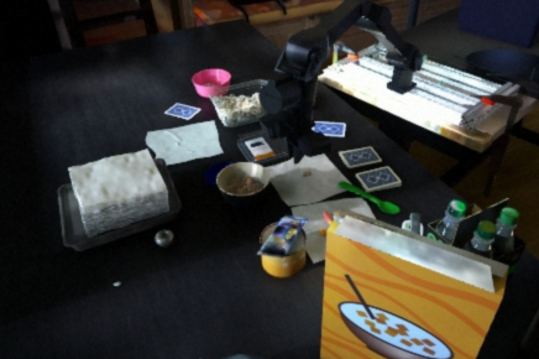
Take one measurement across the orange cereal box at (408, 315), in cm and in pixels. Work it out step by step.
Real span ≈ 19.0 cm
Opposite edges: (324, 286), (483, 341)
Apparent span = √((483 - 324)² + (341 - 286)²) = 168 px
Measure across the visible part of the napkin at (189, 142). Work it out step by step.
Real span ≈ 17.3 cm
Opposite edges: (152, 149), (218, 137)
Apparent span = √((218 - 152)² + (149 - 137)²) = 67 px
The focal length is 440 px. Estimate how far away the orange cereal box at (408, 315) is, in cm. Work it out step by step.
Depth = focal length · real span / apparent span = 440 · 19.0 / 168 = 49.8 cm
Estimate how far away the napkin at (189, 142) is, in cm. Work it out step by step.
Depth = focal length · real span / apparent span = 440 · 17.3 / 67 = 113.6 cm
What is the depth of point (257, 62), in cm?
155.7
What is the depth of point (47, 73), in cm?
151.7
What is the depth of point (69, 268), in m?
0.845
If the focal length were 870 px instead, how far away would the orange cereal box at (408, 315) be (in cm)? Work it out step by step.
Depth = focal length · real span / apparent span = 870 · 19.0 / 168 = 98.4 cm
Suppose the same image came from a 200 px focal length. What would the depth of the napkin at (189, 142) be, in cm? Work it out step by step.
Depth = focal length · real span / apparent span = 200 · 17.3 / 67 = 51.6 cm
